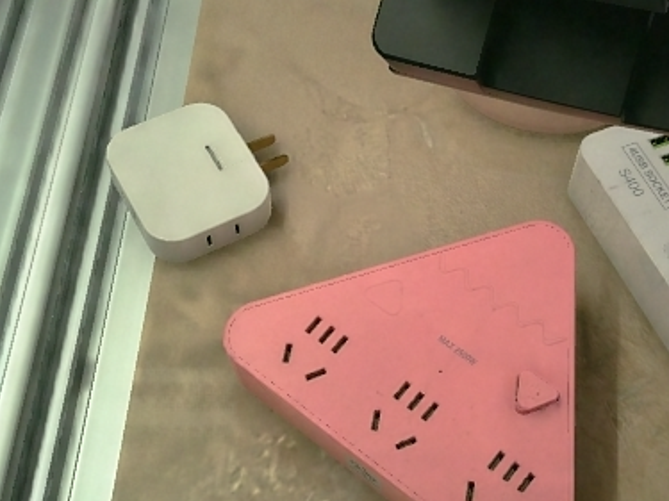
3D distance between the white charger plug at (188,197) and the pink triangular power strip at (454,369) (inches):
5.5
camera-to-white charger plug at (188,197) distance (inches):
19.0
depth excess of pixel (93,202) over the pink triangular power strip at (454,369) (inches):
4.4
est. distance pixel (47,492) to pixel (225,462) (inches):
2.8
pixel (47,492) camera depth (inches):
17.7
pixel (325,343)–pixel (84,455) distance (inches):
4.3
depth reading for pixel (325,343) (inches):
16.7
